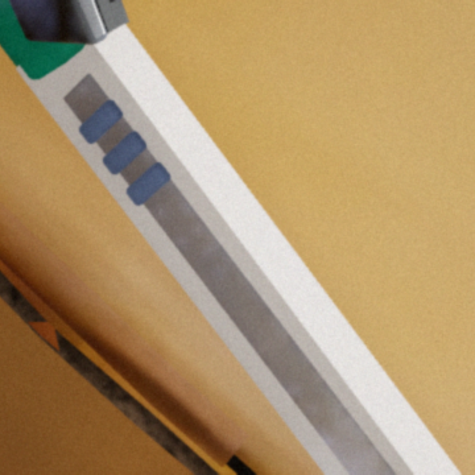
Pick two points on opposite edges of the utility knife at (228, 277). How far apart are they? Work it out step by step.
True span ≈ 2.0 cm
Opposite edges: (195, 303), (283, 237)
Span in pixels = √((283 - 195)² + (303 - 237)²) = 110 px
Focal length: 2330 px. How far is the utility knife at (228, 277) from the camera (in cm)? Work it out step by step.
Distance from the camera = focal length × true span / span in pixels = 2330 × 2.0 / 110 = 42.4 cm
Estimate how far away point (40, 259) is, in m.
0.417
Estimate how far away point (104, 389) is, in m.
0.418
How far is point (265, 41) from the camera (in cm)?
44.6
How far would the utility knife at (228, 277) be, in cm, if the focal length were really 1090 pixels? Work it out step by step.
Distance from the camera = focal length × true span / span in pixels = 1090 × 2.0 / 110 = 19.8 cm
